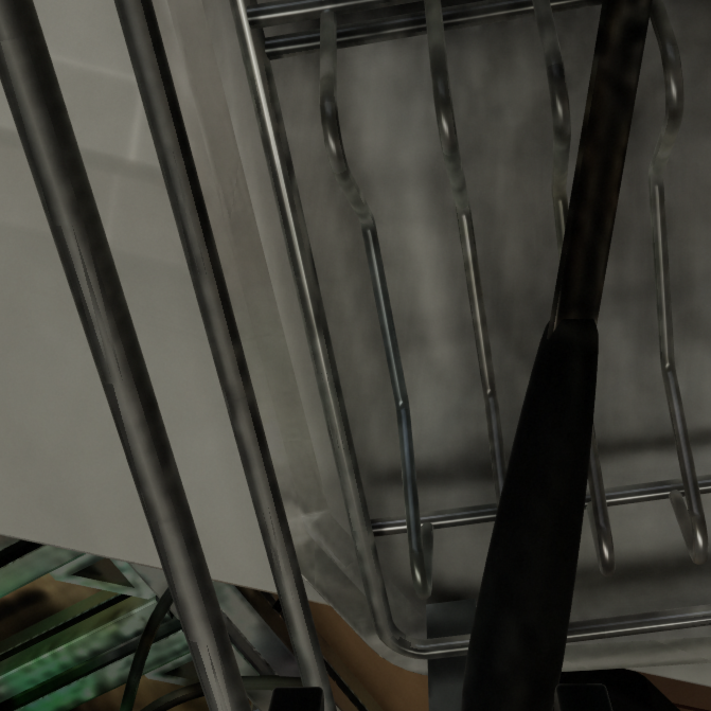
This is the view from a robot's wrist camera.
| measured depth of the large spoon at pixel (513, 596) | 26.7 cm. |
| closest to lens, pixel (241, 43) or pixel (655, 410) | Pixel (241, 43). |
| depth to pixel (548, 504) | 26.1 cm. |
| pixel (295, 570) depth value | 26.1 cm. |
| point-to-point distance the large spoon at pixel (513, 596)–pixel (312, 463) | 9.8 cm. |
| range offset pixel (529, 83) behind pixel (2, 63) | 12.3 cm. |
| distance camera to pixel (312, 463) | 34.9 cm. |
